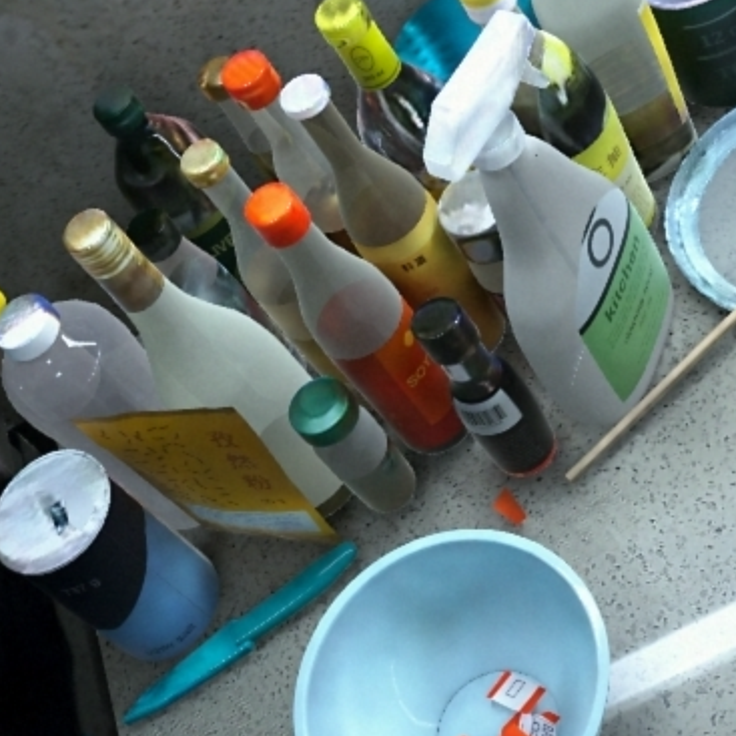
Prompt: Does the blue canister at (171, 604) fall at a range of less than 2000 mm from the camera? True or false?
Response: true

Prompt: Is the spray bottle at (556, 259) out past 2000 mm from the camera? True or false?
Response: false

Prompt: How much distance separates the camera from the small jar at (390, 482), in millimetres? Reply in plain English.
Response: Depth: 1072 mm.

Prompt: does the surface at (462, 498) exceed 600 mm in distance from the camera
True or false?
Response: true

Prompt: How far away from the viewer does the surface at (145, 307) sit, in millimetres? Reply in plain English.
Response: I'd say 967 mm.

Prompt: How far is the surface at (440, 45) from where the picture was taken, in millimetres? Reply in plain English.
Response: Looks like 1099 mm.

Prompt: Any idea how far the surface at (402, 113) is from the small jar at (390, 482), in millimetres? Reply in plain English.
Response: It comes to 232 mm.

